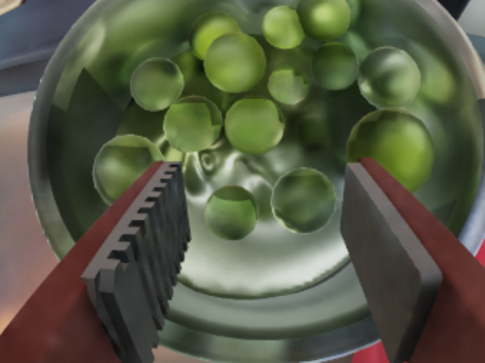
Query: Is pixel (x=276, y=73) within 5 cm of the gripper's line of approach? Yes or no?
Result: Yes
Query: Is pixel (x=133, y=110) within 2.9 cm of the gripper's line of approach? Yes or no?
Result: No
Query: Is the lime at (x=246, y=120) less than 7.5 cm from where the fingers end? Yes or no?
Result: Yes
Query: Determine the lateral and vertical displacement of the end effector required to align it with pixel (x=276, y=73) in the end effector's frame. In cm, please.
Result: 0.6 cm right and 2.3 cm up
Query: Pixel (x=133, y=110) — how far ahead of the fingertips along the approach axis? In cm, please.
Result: ~7.7 cm
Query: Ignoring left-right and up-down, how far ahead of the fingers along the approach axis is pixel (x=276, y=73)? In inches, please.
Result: ~2.9 in
